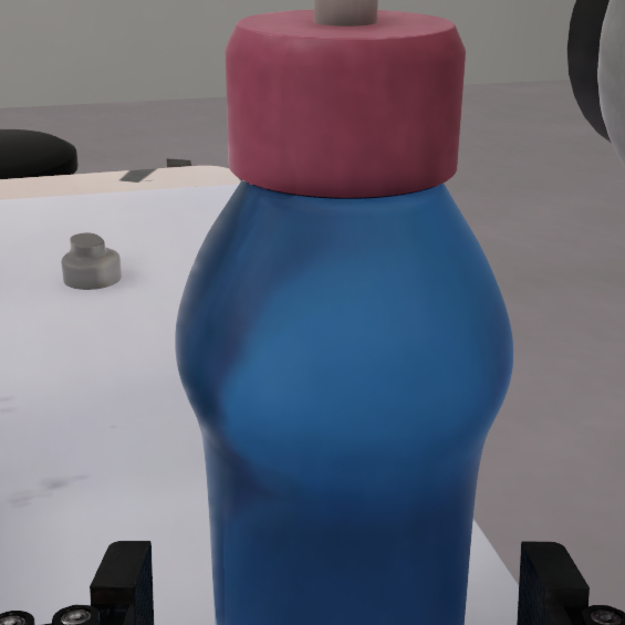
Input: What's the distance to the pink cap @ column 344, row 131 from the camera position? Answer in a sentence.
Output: It's about 133 mm away.
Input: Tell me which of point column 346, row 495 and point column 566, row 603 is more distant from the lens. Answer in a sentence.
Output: Point column 566, row 603 is further.
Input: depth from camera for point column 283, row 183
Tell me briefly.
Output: About 138 mm from the camera.
